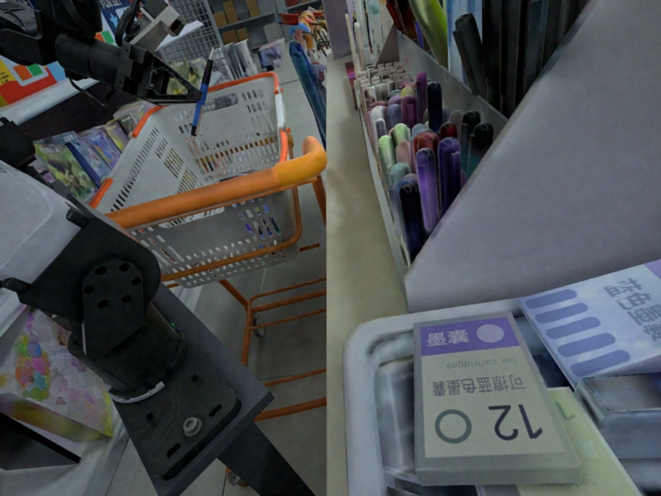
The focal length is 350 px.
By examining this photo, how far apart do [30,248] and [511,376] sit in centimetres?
26.1

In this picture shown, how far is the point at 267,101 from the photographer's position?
0.881 metres

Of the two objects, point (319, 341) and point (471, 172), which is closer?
point (471, 172)

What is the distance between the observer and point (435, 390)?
166mm

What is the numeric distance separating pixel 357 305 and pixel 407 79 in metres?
0.235

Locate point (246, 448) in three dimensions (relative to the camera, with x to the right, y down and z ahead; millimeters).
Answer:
(-99, 238, 413)

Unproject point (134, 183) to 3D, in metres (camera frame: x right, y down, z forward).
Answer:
(-0.391, -0.129, 0.693)

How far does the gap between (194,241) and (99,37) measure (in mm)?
1528

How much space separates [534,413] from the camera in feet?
0.466

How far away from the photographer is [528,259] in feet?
0.665

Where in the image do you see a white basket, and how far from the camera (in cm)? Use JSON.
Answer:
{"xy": [213, 130], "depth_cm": 90.7}

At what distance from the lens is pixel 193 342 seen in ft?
1.073

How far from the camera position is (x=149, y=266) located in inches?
9.61

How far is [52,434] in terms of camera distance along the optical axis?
107.7 cm

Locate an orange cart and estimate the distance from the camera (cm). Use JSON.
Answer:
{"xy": [168, 205], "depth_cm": 36.1}

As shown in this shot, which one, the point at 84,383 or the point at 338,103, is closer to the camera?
the point at 338,103

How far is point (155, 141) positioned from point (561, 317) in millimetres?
889

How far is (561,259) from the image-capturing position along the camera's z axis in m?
0.203

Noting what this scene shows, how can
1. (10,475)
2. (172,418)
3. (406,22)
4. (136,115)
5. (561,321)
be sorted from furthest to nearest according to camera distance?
(136,115)
(10,475)
(406,22)
(172,418)
(561,321)
